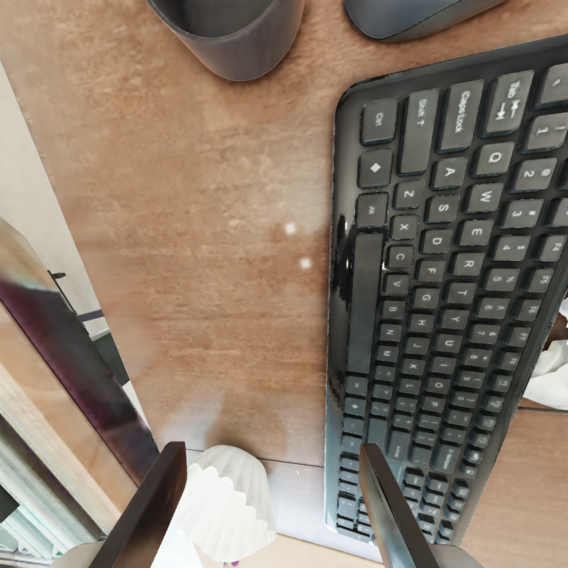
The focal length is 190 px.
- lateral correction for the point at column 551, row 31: Right.
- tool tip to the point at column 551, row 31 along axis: 35 mm.
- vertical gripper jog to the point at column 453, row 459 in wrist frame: Down: 85 mm.
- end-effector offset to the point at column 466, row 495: Right: 168 mm, down: 124 mm and forward: 65 mm.
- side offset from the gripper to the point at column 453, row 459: Right: 150 mm.
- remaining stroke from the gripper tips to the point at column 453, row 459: 62 mm.
